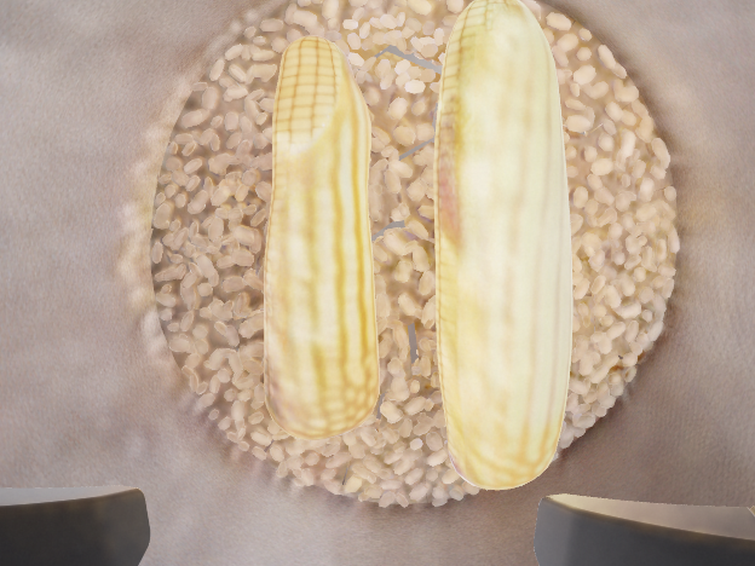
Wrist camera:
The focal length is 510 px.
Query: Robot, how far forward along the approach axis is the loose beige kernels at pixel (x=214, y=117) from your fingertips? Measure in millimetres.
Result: 154 millimetres
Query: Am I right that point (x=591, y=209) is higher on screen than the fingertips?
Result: yes
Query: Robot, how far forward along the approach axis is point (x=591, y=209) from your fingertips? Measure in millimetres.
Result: 136 millimetres
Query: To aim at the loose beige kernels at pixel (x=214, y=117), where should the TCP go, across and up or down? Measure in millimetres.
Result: left 68 millimetres and up 102 millimetres
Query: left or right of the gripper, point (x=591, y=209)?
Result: right
